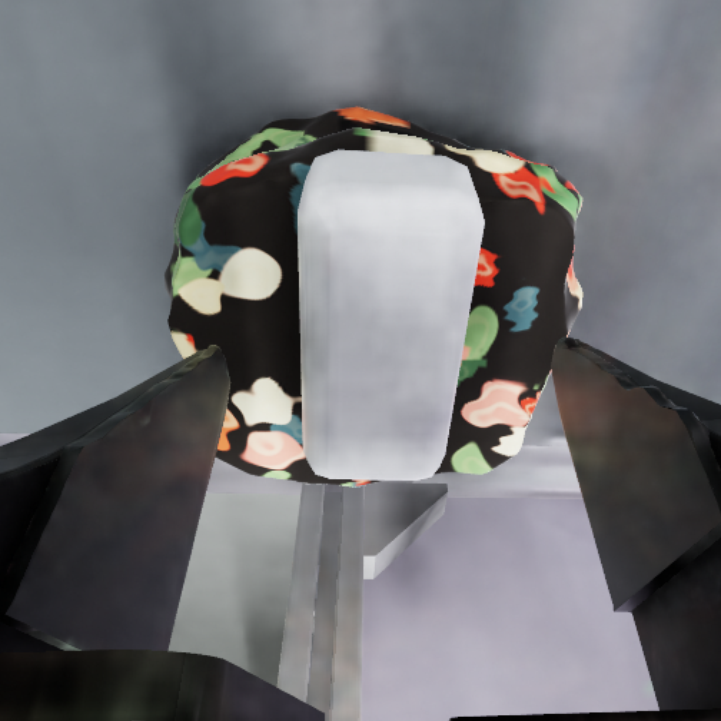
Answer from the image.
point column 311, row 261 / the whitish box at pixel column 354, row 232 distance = 0.5 inches
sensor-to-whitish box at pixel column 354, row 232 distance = 4.7 inches
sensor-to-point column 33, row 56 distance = 6.9 inches
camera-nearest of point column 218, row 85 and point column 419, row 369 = Point column 419, row 369
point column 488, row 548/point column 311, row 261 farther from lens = Point column 488, row 548
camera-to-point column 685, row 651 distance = 3.9 inches
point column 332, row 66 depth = 6.9 inches
